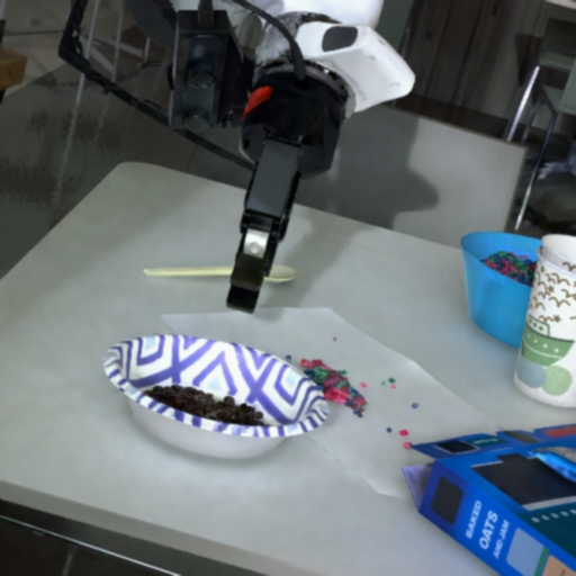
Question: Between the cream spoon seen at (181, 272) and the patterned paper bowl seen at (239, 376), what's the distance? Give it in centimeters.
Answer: 23.7

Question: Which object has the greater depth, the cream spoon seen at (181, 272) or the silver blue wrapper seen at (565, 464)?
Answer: cream spoon

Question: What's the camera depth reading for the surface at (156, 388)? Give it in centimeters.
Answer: 97.5

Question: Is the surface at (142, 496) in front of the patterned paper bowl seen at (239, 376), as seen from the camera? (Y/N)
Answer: Y

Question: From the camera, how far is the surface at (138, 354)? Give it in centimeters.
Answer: 97.4

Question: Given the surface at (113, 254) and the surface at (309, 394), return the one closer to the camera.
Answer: surface at (309, 394)

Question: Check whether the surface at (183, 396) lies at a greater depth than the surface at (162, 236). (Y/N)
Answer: N

